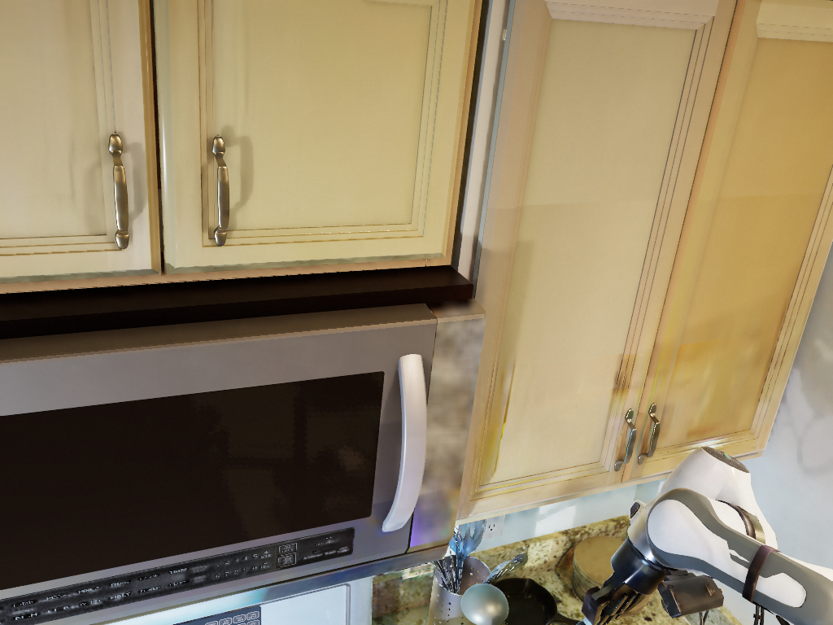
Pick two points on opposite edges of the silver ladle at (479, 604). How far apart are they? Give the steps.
Actual size ~ 9.0 cm
Edge pixels: (460, 604), (508, 604)
Apparent size = 508 - 460 = 48 px
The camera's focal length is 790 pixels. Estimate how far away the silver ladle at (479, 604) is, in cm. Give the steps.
Distance from the camera = focal length * actual size / apparent size = 790 * 9.0 / 48 = 148.1 cm
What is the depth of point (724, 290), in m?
1.327
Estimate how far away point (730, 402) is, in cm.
145.9
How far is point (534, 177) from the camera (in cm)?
107.2
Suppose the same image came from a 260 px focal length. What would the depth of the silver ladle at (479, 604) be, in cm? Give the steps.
Distance from the camera = focal length * actual size / apparent size = 260 * 9.0 / 48 = 48.8 cm
